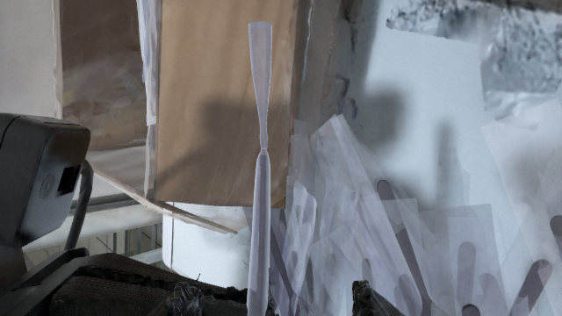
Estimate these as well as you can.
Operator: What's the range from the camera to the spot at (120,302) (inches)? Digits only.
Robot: 5
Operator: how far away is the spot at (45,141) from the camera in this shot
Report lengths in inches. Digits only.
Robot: 5
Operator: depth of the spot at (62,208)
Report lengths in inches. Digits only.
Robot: 6
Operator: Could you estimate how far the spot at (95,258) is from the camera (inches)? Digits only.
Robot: 7
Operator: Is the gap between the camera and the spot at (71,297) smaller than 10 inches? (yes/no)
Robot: yes
